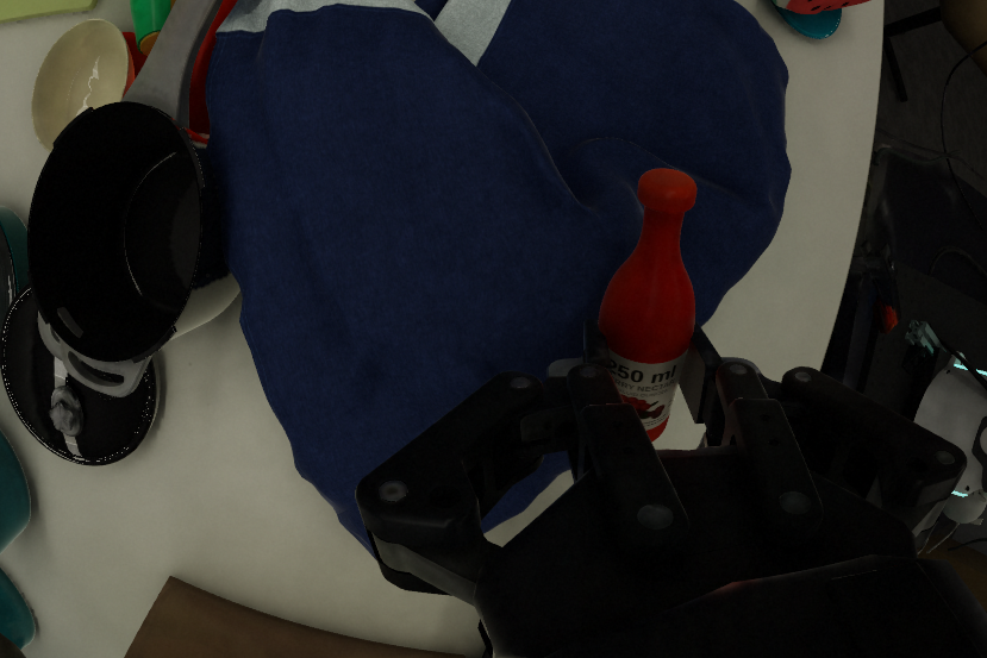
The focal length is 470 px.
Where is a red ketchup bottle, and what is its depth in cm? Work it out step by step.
Position in the image: (662, 286)
Endpoints: (606, 290), (695, 314)
Size in the image = √((695 - 606)² + (314 - 290)²) = 92 px
Actual size ≈ 2.9 cm
Distance from the camera = focal length · actual size / size in the image = 470 · 2.9 / 92 = 14.8 cm
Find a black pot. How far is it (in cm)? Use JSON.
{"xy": [142, 226], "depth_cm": 20.3}
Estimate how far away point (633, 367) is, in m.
0.148
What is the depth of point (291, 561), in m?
0.240
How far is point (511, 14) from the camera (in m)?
0.261
